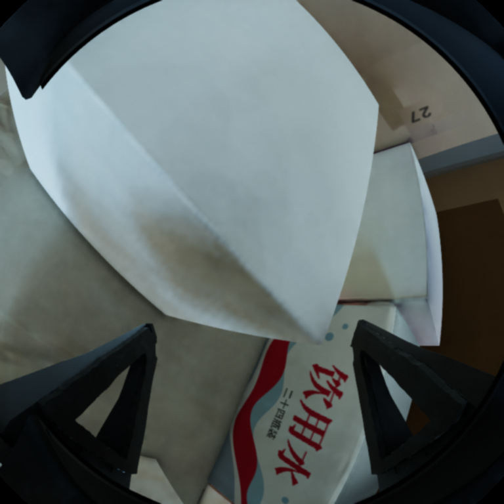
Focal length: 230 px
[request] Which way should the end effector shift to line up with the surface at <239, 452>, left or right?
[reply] left
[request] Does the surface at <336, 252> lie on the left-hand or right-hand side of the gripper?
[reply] right
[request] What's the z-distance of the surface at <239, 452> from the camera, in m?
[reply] 0.237 m
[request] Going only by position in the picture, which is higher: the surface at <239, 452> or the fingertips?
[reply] the fingertips
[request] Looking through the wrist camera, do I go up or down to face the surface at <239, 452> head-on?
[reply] down
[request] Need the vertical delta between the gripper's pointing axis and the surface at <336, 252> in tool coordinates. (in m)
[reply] 0.031 m up
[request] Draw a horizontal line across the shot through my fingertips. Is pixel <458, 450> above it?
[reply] no
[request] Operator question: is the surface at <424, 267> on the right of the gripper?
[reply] yes
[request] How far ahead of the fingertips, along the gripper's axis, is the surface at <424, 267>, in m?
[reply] 0.134 m
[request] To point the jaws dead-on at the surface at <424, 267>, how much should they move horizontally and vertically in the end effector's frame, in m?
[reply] 0.210 m right / 0.041 m down
